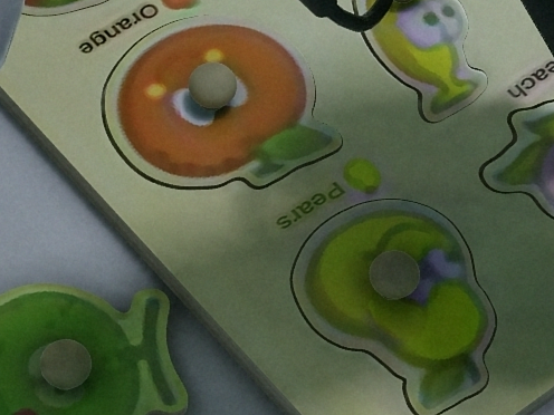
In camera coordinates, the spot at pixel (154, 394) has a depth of seventy-four centimetres.
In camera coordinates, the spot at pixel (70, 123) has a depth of seventy-seven centimetres.
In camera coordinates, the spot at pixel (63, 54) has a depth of seventy-nine centimetres.
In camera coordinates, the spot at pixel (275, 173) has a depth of seventy-seven centimetres.
